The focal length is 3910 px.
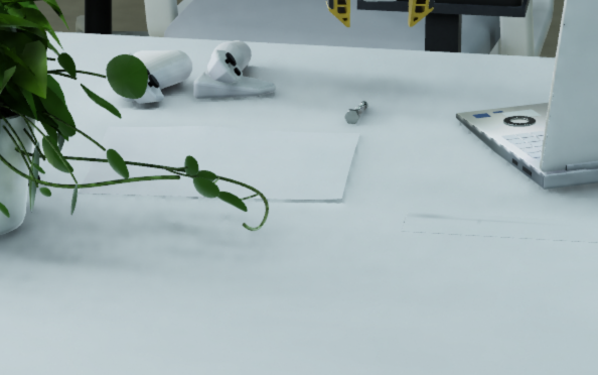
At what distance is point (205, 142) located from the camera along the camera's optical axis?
172.97 inches

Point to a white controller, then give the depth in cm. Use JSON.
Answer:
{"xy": [225, 79], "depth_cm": 454.2}

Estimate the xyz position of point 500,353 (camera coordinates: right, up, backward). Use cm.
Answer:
(19.7, -16.2, -381.3)

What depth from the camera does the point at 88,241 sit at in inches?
161.25

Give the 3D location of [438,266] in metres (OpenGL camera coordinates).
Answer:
(0.144, -0.082, -4.037)

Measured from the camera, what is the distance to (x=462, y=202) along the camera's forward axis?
13.859 feet

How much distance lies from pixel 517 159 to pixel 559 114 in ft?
0.370

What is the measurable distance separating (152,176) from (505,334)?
468mm

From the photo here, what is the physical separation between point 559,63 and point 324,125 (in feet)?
1.255

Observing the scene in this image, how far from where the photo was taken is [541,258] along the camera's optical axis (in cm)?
406.3

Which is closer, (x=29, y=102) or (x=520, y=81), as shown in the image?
(x=29, y=102)

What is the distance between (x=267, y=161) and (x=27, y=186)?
0.324 meters

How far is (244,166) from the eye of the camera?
4320 millimetres

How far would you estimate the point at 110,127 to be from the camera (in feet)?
14.575

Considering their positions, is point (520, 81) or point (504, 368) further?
point (520, 81)

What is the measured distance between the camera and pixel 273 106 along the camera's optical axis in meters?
4.527

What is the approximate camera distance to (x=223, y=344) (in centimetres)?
382.7
